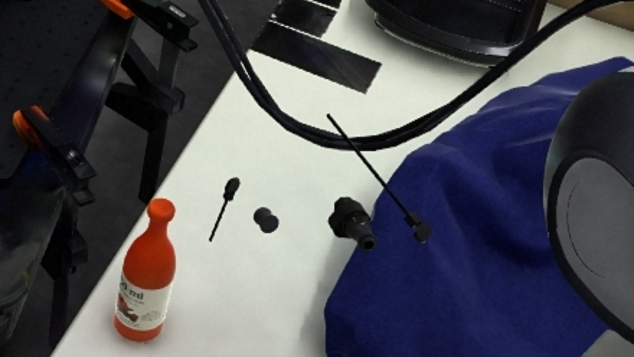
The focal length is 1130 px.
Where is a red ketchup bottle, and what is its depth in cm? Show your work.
Location: (153, 252)
Opposite edges: (122, 265), (174, 275)
Size in the image = √((174 - 122)² + (275 - 265)²) = 53 px
True size ≈ 3.2 cm
Distance = focal length × true size / size in the image = 1130 × 3.2 / 53 = 68.2 cm
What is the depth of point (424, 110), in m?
0.939
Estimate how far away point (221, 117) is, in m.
0.897
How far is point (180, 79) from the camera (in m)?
2.153
